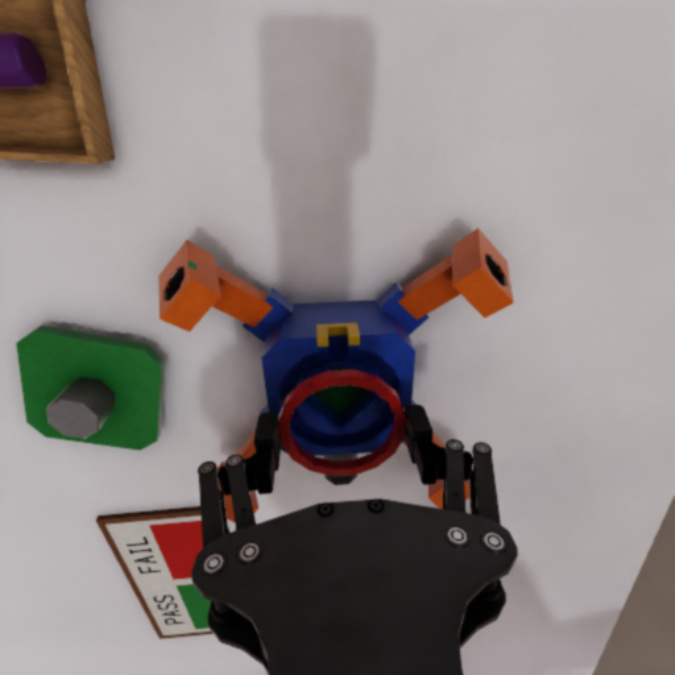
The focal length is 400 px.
L/R offset to the lid from the tips? Tell me briefly. About 13 cm to the left, I think.
L/R offset to the housing seen at x=388, y=356 from the tips? Tell me briefly. About 2 cm to the right, I think.
How far must the jaws travel forward to reach the level of the lid? Tell me briefly. I'd say 3 cm.
Range to the housing seen at x=388, y=356? Tell me briefly. 18 cm from the camera.
